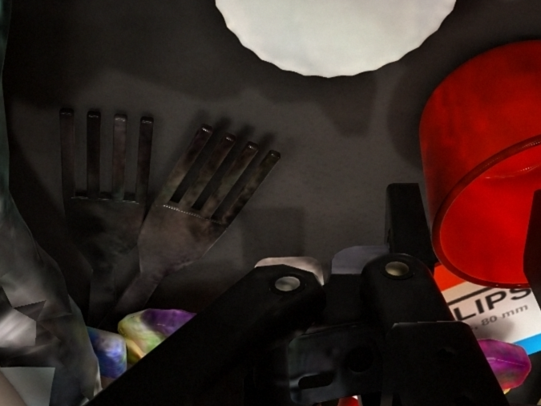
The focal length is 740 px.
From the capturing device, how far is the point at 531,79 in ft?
0.53

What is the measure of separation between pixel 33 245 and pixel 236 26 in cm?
7.7

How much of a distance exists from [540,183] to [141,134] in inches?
4.31

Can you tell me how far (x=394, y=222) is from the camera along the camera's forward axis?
0.14m

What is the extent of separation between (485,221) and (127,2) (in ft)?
0.35

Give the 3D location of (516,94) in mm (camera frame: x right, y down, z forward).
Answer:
(54, -24, 161)

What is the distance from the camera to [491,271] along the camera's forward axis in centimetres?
18.9

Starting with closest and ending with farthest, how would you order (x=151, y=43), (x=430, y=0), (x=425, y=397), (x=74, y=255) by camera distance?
1. (x=425, y=397)
2. (x=430, y=0)
3. (x=151, y=43)
4. (x=74, y=255)

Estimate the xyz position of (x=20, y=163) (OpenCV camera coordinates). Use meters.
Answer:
(-0.065, -0.010, 0.198)

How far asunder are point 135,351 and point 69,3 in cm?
12.8

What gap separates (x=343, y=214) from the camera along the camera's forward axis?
22.2 centimetres

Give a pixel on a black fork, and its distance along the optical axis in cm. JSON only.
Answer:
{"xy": [123, 217], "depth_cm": 21.1}

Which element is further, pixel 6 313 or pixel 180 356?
pixel 6 313

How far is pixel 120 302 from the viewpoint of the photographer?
9.30 inches

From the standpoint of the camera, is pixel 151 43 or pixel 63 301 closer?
pixel 151 43

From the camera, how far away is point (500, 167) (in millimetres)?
205

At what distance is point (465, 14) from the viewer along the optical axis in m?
0.17

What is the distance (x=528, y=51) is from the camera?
0.559 ft
